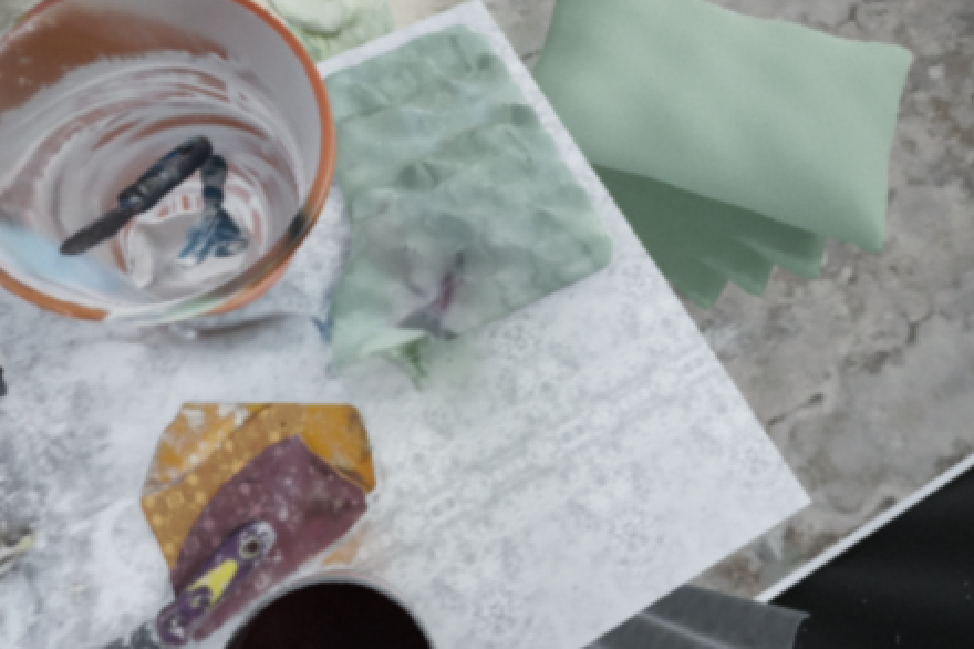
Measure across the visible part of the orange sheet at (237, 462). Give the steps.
Physical size ≈ 20.9 cm
Edge pixels: (139, 500), (362, 415)
Apparent size = √((362 - 139)² + (500 - 415)²) = 239 px
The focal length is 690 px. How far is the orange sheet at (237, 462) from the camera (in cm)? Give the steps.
Depth = focal length × physical size / apparent size = 690 × 20.9 / 239 = 60.3 cm
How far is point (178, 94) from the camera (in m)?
0.637
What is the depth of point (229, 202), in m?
0.691
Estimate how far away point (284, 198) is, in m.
0.689
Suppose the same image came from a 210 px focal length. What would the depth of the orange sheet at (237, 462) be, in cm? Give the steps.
Depth = focal length × physical size / apparent size = 210 × 20.9 / 239 = 18.4 cm
